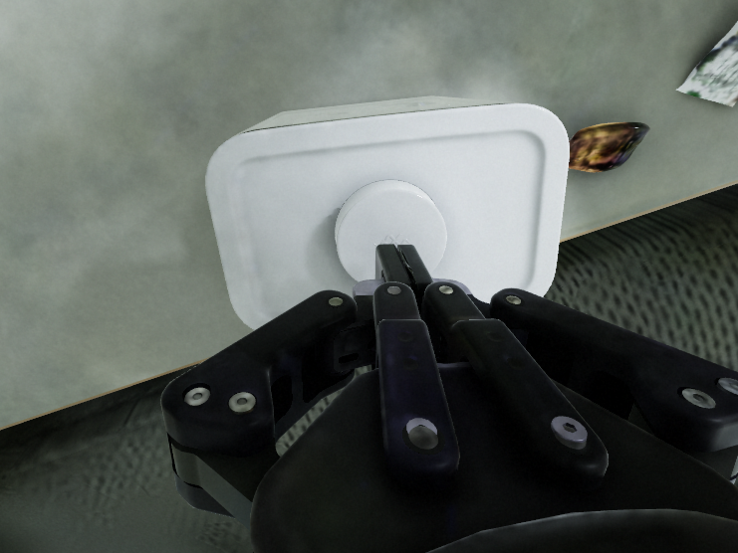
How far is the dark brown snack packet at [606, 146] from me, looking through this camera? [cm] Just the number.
31.5
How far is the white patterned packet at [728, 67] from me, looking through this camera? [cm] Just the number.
32.1
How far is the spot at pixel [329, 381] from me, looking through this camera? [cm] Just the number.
12.5
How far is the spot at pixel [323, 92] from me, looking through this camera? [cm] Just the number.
30.9
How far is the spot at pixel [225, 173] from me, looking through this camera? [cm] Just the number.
17.4
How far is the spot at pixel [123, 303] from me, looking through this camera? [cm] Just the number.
37.8
